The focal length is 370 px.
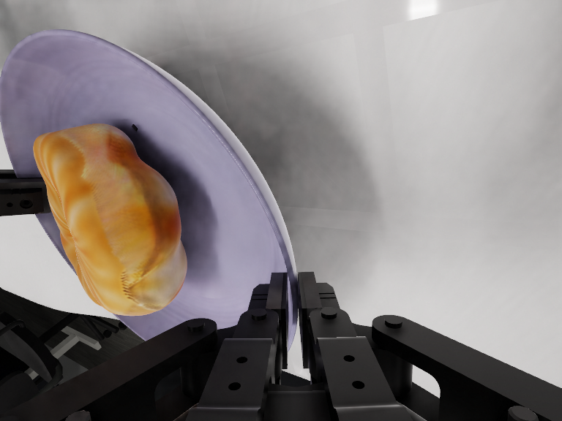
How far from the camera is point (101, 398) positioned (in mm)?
80

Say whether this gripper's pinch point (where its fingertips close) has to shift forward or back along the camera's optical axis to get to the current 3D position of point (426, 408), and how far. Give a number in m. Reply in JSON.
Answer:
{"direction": "back", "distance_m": 0.051}

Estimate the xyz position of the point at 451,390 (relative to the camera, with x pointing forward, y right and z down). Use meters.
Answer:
(0.086, 0.040, 0.042)

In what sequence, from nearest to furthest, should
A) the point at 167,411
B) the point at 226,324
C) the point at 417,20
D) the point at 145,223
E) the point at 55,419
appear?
1. the point at 55,419
2. the point at 167,411
3. the point at 417,20
4. the point at 145,223
5. the point at 226,324

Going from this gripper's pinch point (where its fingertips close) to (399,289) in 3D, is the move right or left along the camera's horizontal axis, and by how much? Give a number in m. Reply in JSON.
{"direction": "right", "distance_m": 0.060}

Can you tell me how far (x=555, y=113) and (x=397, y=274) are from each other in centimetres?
10.3

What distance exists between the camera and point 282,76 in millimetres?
174

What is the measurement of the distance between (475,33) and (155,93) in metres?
0.128

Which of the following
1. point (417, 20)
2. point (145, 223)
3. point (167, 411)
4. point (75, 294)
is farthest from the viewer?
point (75, 294)

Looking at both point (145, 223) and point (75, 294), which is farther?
point (75, 294)

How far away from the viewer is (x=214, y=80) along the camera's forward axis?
195mm

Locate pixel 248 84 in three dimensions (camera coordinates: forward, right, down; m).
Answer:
(0.185, -0.016, -0.064)

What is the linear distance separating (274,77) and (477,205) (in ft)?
0.356

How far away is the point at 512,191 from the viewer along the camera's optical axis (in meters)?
0.147

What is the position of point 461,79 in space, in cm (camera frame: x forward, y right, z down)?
(13.7, 6.7, -4.9)

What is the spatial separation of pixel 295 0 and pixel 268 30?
0.018m

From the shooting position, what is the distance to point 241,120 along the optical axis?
199 mm

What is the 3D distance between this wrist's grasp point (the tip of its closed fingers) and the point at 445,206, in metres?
0.080

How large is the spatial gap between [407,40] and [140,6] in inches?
5.56

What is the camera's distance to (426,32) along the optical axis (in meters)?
0.135

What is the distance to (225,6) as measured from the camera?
0.559ft

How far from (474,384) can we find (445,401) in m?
0.011

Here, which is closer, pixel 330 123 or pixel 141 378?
pixel 141 378

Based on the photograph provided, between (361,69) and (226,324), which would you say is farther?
(226,324)

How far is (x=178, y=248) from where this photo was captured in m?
0.190

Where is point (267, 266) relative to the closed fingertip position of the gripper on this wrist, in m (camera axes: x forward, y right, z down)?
(0.032, -0.012, -0.009)

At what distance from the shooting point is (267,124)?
0.629 ft
